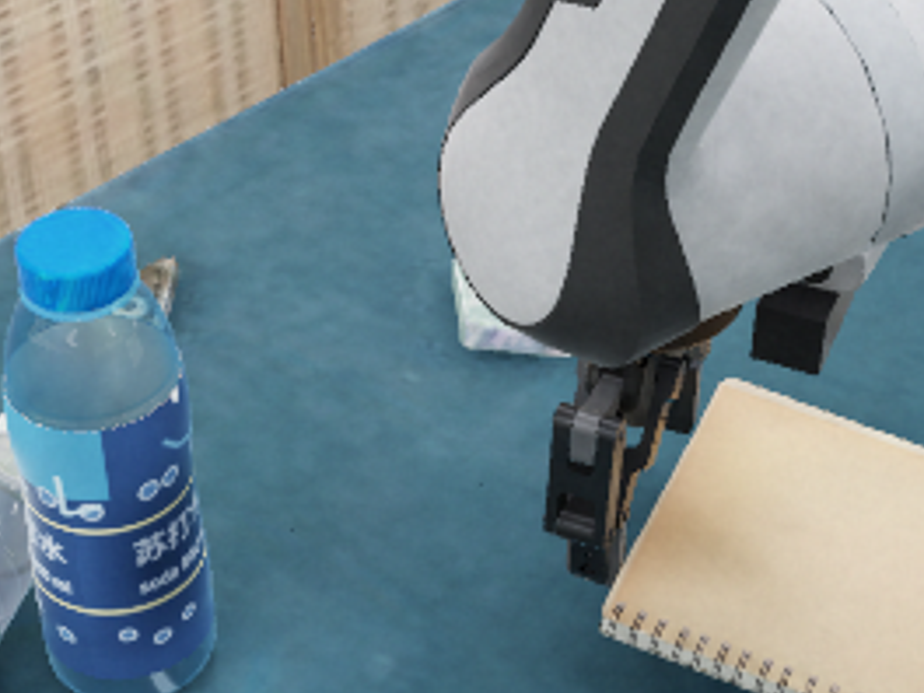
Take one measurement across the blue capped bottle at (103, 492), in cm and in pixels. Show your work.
Physical span ~ 6.4 cm
Edge pixels: (25, 507), (195, 476)
Span in the image = sqrt((195 - 25)**2 + (507 - 476)**2) = 173 px
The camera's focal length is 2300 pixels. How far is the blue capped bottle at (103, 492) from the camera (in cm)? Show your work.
Depth = focal length * physical span / span in the image = 2300 * 6.4 / 173 = 85.1 cm
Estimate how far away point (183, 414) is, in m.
0.844
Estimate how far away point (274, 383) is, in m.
1.062
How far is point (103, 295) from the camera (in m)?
0.798
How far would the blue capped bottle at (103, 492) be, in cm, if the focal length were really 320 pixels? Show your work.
Depth = focal length * physical span / span in the image = 320 * 6.4 / 173 = 11.8 cm
